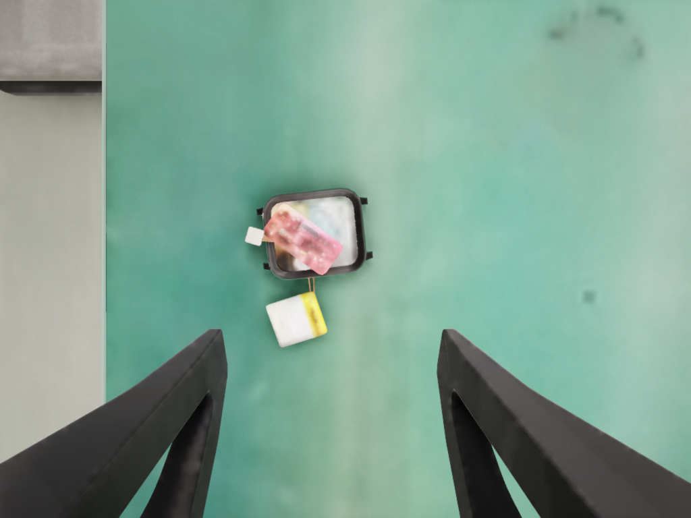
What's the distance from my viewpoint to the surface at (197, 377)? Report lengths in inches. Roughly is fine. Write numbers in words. four inches
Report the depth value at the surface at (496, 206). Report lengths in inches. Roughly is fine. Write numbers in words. eight inches
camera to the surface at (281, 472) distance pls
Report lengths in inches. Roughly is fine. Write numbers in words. nine inches
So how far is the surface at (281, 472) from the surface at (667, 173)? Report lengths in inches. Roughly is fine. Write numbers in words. nine inches
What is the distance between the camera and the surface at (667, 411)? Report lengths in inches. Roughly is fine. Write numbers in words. nine inches
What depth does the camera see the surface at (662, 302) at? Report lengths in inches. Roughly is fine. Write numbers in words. nine inches
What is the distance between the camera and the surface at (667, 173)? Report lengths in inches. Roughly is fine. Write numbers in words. nine inches
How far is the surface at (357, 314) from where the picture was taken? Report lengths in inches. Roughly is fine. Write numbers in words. nine inches
